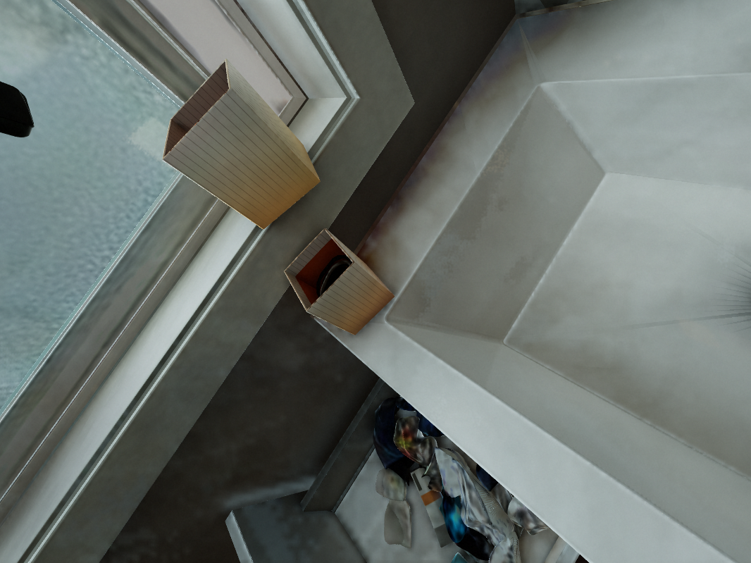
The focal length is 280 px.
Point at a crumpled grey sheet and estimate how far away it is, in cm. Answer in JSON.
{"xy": [493, 523], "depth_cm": 33.5}
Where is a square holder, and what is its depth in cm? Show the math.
Pixel: (349, 296)
Endpoints: (300, 252), (369, 321)
Size in the image = √((369 - 300)² + (321 - 252)²) = 98 px
True size ≈ 10.4 cm
Depth = focal length × true size / size in the image = 280 × 10.4 / 98 = 29.7 cm
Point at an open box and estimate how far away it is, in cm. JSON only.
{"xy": [208, 152], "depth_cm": 20.1}
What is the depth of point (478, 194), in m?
0.324
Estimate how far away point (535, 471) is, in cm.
19.8
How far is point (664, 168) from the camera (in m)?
0.324
